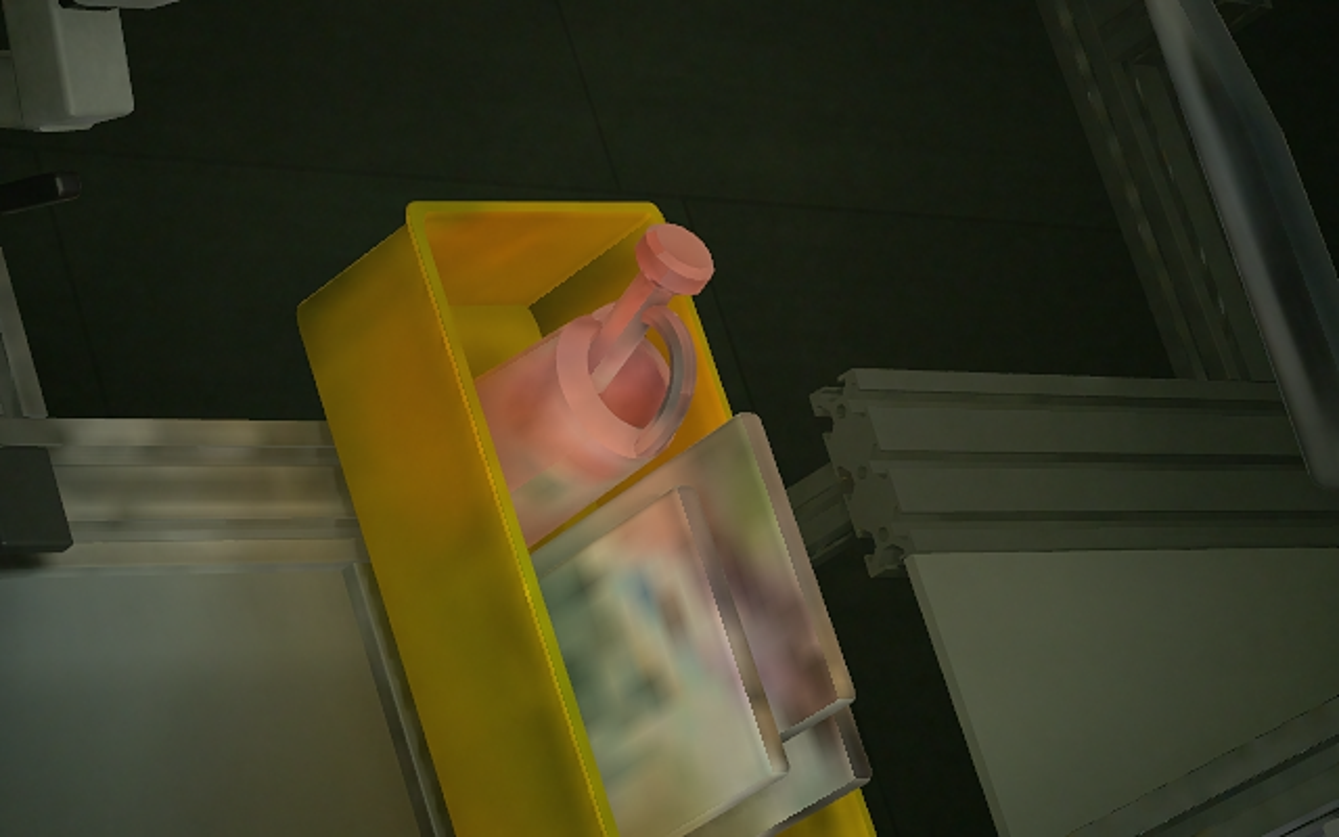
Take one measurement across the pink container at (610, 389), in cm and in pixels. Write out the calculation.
Actual size ≈ 6.1 cm
Edges: (557, 328), (662, 449)
Apparent size = √((662 - 557)² + (449 - 328)²) = 160 px
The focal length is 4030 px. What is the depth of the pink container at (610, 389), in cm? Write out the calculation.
Depth = focal length · actual size / apparent size = 4030 · 6.1 / 160 = 153.6 cm
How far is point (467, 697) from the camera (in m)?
1.48
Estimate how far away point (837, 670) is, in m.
1.43
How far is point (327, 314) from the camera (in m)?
1.54
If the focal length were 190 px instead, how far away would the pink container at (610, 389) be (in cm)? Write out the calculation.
Depth = focal length · actual size / apparent size = 190 · 6.1 / 160 = 7.2 cm
